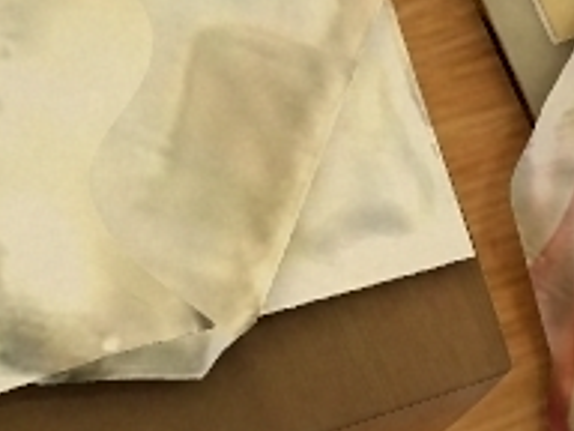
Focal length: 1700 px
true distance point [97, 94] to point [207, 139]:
31 millimeters
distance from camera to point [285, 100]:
457 millimeters
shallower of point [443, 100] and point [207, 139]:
point [207, 139]
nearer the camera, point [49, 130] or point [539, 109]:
point [49, 130]
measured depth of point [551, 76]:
661 millimeters
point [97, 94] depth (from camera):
445 millimeters
